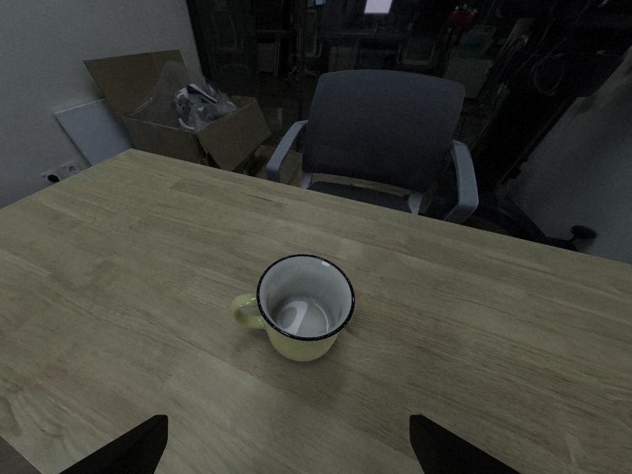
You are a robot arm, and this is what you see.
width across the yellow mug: 3.6 inches
